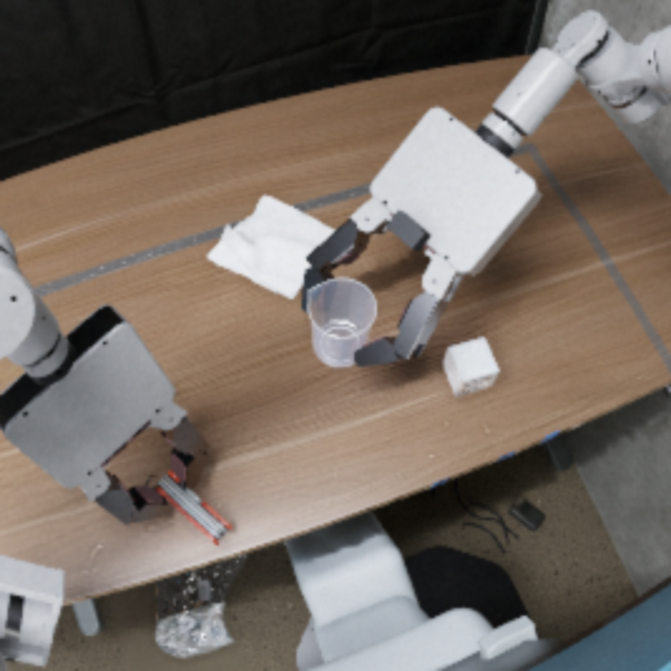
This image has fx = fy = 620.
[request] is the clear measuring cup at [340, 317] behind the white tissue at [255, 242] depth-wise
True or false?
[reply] False
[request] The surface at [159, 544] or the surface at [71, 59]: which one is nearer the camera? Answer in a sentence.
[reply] The surface at [159, 544] is closer.
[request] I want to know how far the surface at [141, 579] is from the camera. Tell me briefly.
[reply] 0.700 meters.
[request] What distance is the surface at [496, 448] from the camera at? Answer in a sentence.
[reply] The surface at [496, 448] sits about 0.781 meters away.
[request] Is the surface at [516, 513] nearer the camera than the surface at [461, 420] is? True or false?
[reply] False
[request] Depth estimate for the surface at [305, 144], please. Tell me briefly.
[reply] 1.024 meters, roughly.
